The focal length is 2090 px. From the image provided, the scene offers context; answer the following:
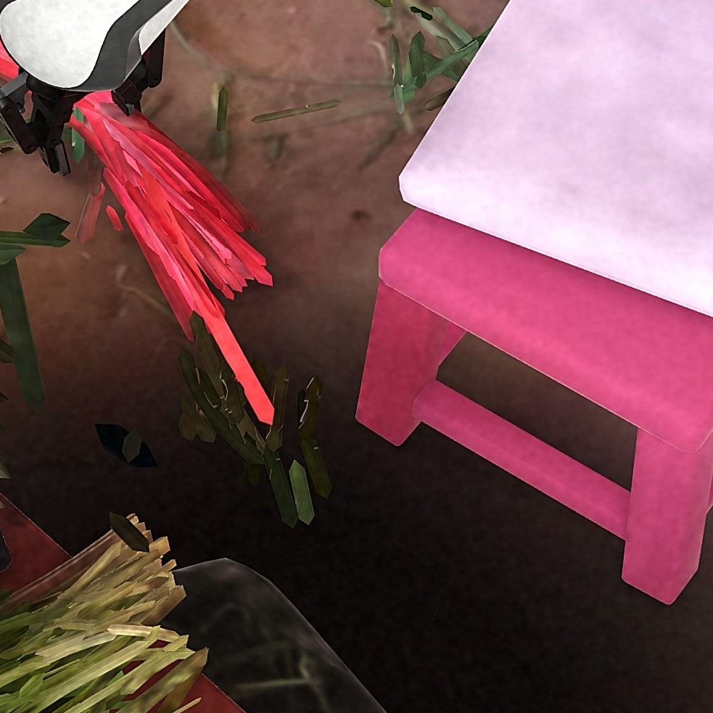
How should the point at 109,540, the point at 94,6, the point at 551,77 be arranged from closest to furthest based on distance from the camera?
the point at 109,540 < the point at 94,6 < the point at 551,77

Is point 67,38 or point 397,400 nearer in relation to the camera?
point 67,38

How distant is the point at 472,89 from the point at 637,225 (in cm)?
14.4

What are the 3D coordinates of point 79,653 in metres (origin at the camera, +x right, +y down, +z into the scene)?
(-0.138, 0.148, 1.037)

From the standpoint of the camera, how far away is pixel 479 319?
4.078 feet

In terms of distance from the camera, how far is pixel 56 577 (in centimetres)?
106.0

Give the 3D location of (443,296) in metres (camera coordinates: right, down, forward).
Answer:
(0.052, -0.036, 1.250)

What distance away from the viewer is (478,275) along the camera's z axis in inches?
49.16

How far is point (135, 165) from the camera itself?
5.017 feet

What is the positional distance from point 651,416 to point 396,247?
0.186 metres

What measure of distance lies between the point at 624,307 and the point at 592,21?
0.198 m

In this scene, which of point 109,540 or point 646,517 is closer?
point 109,540

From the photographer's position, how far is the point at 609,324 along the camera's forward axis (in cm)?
122.7

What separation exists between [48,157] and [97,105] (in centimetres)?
5.7

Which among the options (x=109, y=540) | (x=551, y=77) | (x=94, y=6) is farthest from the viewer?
(x=551, y=77)

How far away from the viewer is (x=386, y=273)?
1.271 m

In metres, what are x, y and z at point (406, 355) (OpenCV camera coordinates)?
(0.032, -0.001, 1.322)

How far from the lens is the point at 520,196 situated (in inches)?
48.60

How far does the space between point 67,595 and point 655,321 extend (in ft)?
1.313

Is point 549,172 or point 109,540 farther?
point 549,172

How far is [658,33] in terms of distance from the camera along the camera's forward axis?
130.6 cm

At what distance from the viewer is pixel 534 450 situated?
1.341 m

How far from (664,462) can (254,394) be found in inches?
12.07
